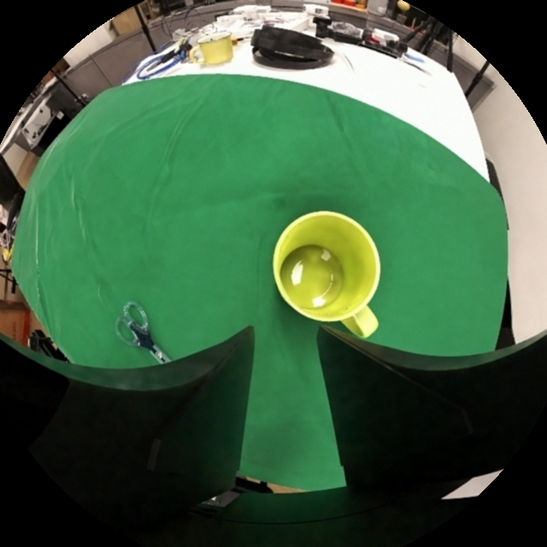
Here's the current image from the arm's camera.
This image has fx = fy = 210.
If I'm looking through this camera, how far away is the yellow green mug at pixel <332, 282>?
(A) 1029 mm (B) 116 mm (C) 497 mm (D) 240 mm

D

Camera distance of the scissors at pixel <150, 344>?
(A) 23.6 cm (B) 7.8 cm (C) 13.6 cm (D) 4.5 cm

A

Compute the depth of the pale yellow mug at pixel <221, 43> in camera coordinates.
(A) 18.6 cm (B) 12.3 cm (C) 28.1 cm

C

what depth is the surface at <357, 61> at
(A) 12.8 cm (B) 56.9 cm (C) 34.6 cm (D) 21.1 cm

C

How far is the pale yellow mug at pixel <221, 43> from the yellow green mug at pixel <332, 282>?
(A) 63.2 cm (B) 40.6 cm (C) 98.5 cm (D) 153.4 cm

A

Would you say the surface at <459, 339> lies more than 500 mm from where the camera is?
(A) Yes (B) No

B

